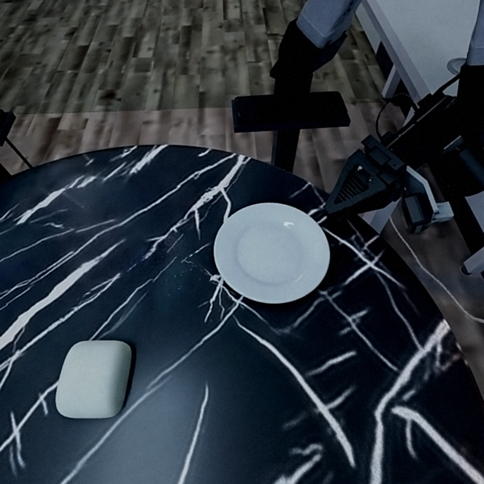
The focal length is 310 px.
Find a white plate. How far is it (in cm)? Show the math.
Pixel: (277, 265)
Opposite edges: (213, 253), (330, 253)
Size in the image = 330 - 213 = 117 px
Actual size ~ 15.4 cm
Depth = focal length * actual size / size in the image = 310 * 15.4 / 117 = 40.8 cm
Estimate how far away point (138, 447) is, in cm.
31.6
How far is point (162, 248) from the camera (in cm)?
43.8
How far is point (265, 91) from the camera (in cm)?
184.4
